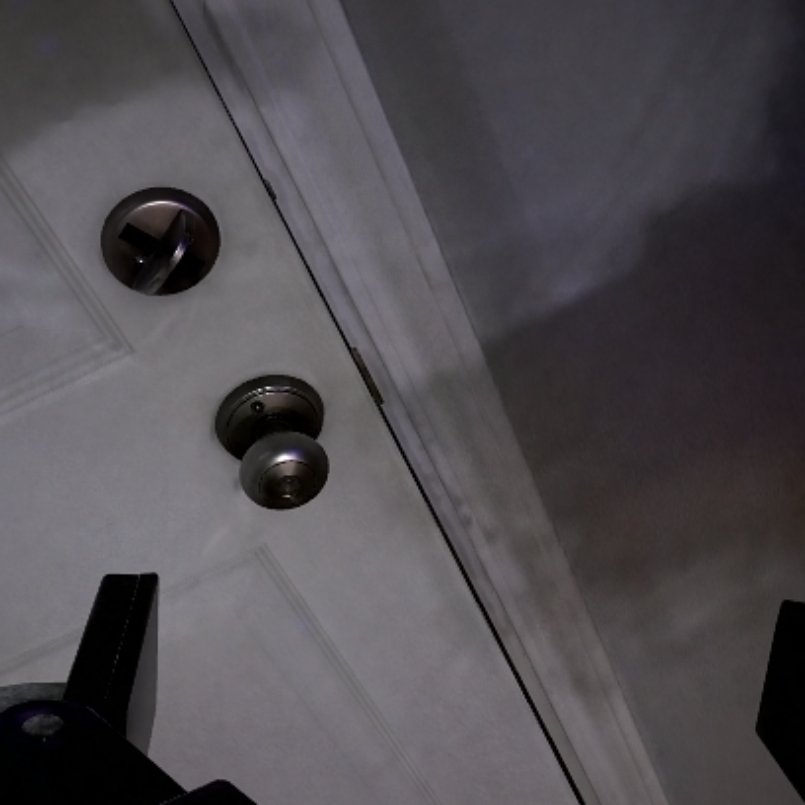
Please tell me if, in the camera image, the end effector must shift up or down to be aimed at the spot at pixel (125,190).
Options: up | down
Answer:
up
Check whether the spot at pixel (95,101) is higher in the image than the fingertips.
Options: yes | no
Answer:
yes
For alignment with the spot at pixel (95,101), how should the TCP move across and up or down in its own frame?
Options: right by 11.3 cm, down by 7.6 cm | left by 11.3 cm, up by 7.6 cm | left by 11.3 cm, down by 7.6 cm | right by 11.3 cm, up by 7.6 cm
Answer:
left by 11.3 cm, up by 7.6 cm
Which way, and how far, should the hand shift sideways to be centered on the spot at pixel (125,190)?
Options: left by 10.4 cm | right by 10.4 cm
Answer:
left by 10.4 cm
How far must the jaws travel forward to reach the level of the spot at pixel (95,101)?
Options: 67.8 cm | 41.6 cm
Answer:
41.6 cm
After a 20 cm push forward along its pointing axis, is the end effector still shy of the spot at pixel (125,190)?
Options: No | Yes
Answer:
Yes
